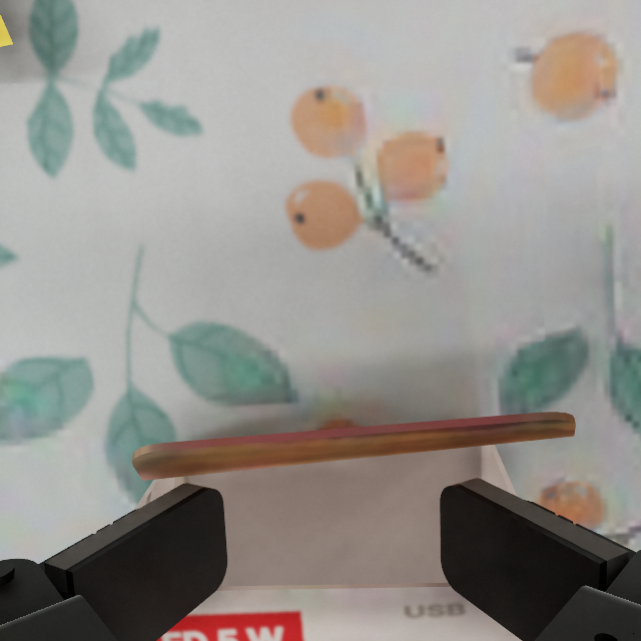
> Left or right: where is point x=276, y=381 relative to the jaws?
left
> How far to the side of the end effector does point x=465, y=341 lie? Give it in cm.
4.2cm to the right
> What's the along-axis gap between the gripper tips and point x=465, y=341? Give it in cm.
about 6.9cm
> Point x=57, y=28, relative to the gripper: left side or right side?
left
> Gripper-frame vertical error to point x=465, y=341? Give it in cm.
2.2cm up
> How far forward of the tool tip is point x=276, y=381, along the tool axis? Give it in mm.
about 71mm
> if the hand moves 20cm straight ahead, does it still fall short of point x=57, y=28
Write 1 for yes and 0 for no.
0
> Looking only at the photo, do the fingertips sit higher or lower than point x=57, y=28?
lower
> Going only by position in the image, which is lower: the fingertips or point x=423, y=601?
point x=423, y=601
